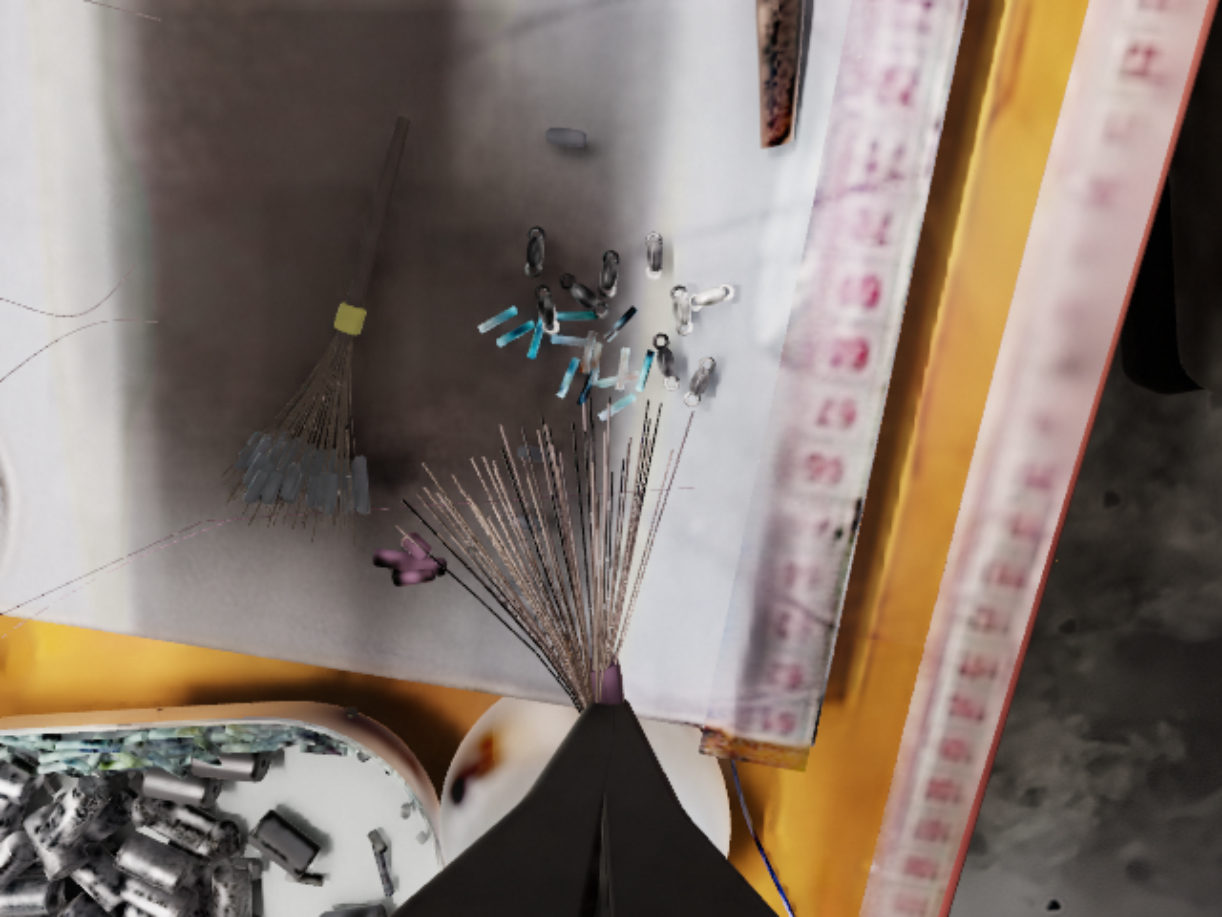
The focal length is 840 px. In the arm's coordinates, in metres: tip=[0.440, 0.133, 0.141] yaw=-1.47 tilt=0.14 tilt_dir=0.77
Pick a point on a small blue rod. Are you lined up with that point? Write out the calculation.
Small blue rod: at (644, 375)
Where the gripper would land: (636, 595)
Offset right in the picture ≈ -0.001 m
Offset up in the picture ≈ 0.041 m
Picture right, in the arm's axes = (cos(yaw), sin(yaw)) = (cos(-1.47), sin(-1.47)) = (0.101, -0.995)
Picture up, in the arm's axes = (-sin(yaw), cos(yaw)) = (0.995, 0.101)
Move = offset right · picture right + offset up · picture up = -0.001 · (0.101, -0.995) + 0.041 · (0.995, 0.101) = (0.041, 0.005) m
Target = tip + move = (0.440, 0.133) + (0.041, 0.005) = (0.481, 0.138) m
Length of the move = √(0.041² + 0.005²) = 0.041 m
Lined up (within 0.02 m)? 0.041 ≥ 0.02, so no
